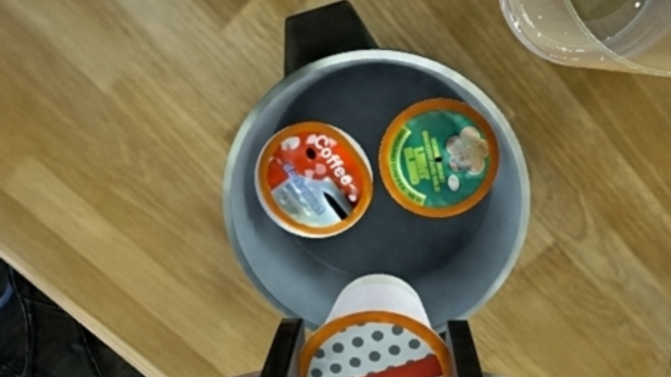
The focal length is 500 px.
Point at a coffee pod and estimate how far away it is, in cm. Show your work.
Location: (400, 360)
Edge pixels: (299, 361), (449, 361)
Size in the image = 449 - 299 = 150 px
True size ≈ 4.6 cm
Distance = focal length * true size / size in the image = 500 * 4.6 / 150 = 15.3 cm
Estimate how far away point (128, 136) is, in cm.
25.5
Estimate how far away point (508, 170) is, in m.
0.218
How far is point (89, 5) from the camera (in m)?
0.237
